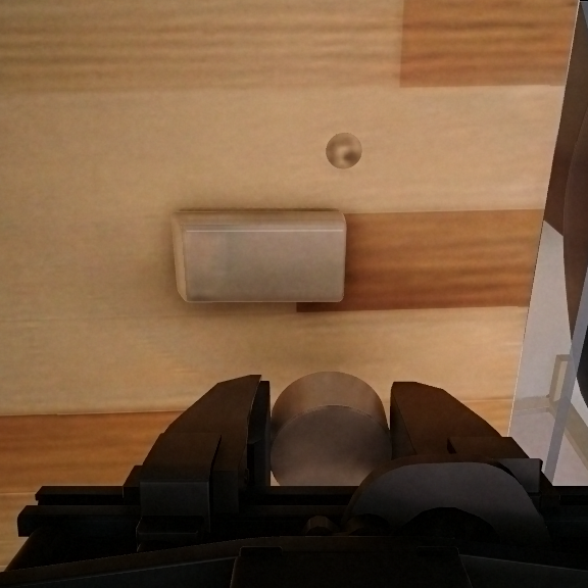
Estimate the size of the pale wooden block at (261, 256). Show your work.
Physical size ≈ 4.2 cm
Opposite edges: (174, 256), (344, 256)
Size in the image = 344 - 174 = 170 px
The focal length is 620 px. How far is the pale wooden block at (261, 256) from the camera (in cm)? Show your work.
Depth = focal length × physical size / size in the image = 620 × 4.2 / 170 = 15.3 cm
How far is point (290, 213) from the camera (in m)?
0.155
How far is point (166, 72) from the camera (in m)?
0.144
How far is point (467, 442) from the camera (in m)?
0.103
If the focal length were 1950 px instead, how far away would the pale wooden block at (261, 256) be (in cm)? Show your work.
Depth = focal length × physical size / size in the image = 1950 × 4.2 / 170 = 48.2 cm
